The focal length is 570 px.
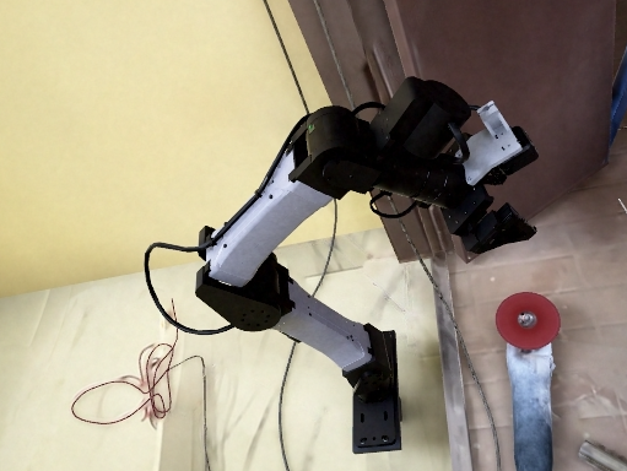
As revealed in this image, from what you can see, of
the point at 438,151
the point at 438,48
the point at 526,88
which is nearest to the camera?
the point at 438,151

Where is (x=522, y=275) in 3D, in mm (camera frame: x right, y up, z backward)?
(397, -75, -1059)

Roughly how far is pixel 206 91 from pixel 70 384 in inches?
31.81

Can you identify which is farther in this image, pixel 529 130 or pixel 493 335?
pixel 493 335

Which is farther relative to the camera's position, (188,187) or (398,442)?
(188,187)

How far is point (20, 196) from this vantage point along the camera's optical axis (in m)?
1.342

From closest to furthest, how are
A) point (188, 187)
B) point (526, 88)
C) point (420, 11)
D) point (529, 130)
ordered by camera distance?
point (420, 11) < point (526, 88) < point (529, 130) < point (188, 187)

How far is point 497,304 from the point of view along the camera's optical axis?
1.042 meters

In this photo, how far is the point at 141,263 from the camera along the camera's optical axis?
153.4 centimetres

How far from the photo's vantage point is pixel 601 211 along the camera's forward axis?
107.7cm

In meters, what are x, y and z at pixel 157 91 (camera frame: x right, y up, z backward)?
(-0.293, 0.274, -1.075)

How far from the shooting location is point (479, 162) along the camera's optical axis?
596 millimetres

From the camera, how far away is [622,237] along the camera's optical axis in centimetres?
103.0

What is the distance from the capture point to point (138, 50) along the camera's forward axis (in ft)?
3.298

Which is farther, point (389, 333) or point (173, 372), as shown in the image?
point (173, 372)

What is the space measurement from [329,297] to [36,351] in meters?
0.794

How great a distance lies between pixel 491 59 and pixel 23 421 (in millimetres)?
1306

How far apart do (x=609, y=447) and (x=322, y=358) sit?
0.565 m

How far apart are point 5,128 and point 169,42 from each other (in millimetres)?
430

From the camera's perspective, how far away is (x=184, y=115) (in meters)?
1.119

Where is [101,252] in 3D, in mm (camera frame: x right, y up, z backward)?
(-544, -40, -1502)

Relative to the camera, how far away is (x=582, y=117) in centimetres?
96.7

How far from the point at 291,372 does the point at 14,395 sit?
729mm
